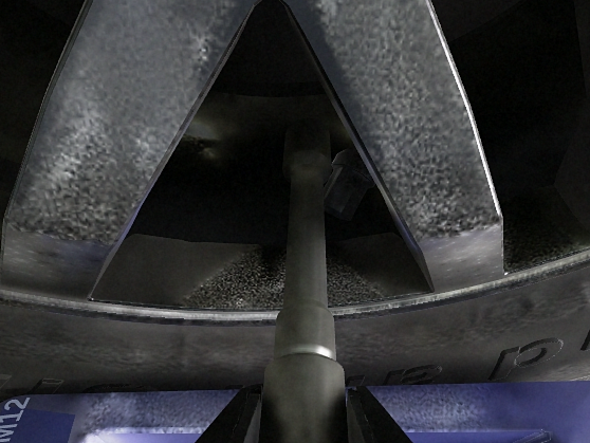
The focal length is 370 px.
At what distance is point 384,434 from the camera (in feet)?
0.218

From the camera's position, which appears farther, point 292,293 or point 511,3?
point 511,3

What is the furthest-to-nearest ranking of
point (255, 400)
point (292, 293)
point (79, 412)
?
point (79, 412)
point (292, 293)
point (255, 400)

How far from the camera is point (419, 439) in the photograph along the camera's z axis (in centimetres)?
15.5

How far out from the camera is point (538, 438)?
0.154 meters

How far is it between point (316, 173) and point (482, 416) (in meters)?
0.127

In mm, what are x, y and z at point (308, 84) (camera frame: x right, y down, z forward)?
(8, -83, 228)

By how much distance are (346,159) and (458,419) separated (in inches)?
4.80

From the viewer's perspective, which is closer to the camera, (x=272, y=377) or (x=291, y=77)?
(x=272, y=377)

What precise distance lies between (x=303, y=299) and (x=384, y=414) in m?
0.039

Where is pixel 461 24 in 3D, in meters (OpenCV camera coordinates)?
(0.074, -0.087, 0.166)

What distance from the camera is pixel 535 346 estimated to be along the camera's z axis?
0.571 feet

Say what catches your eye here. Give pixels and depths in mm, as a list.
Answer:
- silver socket extension bar [294,416]: 79 mm

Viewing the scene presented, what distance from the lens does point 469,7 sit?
0.531 ft

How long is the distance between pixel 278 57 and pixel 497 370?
18.5 centimetres

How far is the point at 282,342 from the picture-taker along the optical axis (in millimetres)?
97

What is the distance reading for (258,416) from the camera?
85 mm

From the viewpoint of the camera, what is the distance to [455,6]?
0.161m
